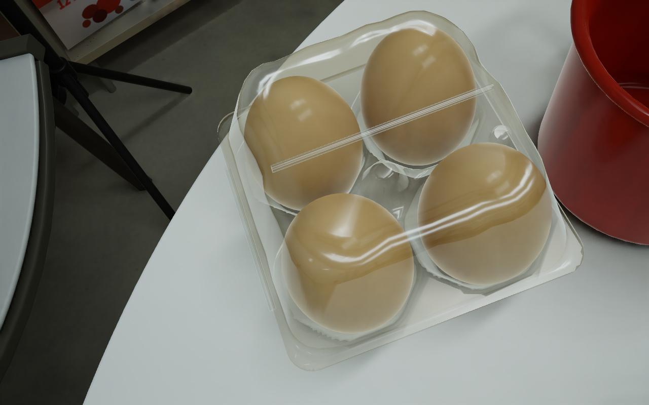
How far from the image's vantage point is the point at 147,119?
1.179 meters

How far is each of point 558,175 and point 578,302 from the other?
4.8cm

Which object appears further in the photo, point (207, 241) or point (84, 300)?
point (84, 300)

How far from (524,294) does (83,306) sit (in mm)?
950

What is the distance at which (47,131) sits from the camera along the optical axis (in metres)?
0.692

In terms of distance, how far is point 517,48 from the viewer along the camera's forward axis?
10.73 inches

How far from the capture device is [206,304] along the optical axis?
0.237 m

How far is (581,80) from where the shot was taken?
0.185 metres

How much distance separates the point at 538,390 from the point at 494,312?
3.1 centimetres

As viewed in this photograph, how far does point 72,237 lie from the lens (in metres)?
1.082

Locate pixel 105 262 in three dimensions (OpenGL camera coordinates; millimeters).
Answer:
(-394, -109, -1051)

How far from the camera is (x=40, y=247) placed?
646 millimetres

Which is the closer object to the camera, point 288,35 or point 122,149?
point 122,149

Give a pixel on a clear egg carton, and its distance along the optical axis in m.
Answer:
(430, 214), 0.165 m

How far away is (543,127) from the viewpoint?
23.4cm

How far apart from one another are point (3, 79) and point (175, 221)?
570 mm

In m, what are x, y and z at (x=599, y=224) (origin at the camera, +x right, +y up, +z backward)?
(0.104, -0.008, -0.221)

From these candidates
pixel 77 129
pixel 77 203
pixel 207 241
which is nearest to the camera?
pixel 207 241
